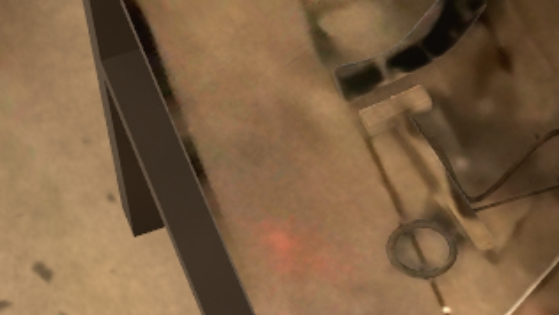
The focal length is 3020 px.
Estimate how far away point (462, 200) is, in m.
2.662
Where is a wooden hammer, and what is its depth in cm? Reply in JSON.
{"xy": [377, 119], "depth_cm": 272.0}
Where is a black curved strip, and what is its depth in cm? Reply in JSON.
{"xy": [384, 71], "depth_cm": 274.2}
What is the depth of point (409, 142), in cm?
271.0
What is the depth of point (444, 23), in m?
2.760
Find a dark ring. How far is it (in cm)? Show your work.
Pixel: (391, 239)
Edge pixels: (391, 233), (452, 264)
Apparent size = √((452 - 391)² + (264 - 233)²) = 68 px
True size ≈ 6.3 cm
Distance from the camera = focal length · true size / apparent size = 3020 · 6.3 / 68 = 279.8 cm
